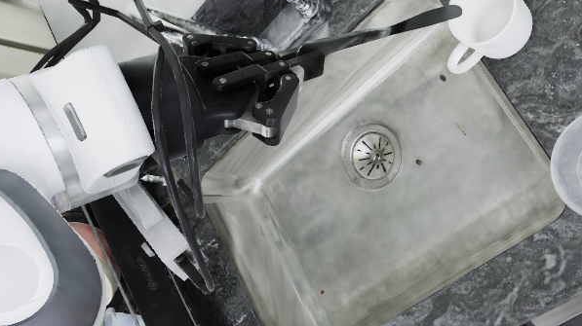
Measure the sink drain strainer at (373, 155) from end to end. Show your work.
True size ~ 8.4 cm
Edge pixels: (373, 132), (373, 180)
Apparent size = 180 - 132 = 48 px
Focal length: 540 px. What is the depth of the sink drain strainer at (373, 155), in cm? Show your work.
Distance = focal length * true size / apparent size = 540 * 8.4 / 48 = 94.5 cm
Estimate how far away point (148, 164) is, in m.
0.37
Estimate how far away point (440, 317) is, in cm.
73.7
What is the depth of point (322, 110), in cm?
95.9
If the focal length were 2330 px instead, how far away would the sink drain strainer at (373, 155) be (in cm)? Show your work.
Distance = focal length * true size / apparent size = 2330 * 8.4 / 48 = 407.8 cm
